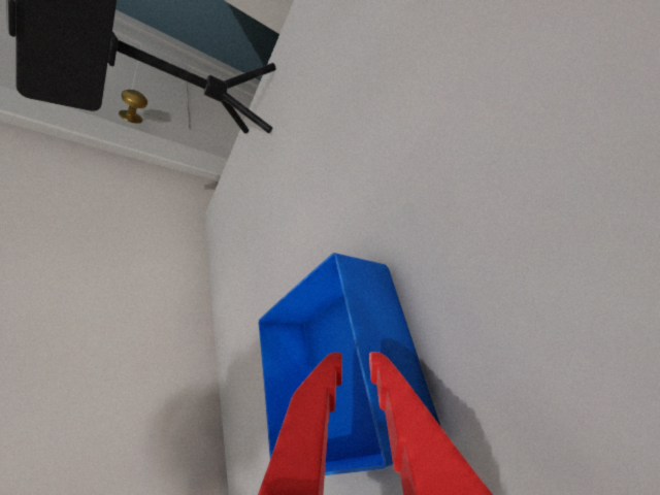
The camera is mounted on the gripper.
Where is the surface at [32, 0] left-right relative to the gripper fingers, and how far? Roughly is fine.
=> Left by 0.26 m
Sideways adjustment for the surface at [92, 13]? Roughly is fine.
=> Left by 0.23 m
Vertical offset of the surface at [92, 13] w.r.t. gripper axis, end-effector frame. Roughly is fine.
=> Up by 0.15 m
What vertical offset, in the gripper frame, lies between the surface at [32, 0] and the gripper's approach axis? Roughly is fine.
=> Up by 0.16 m
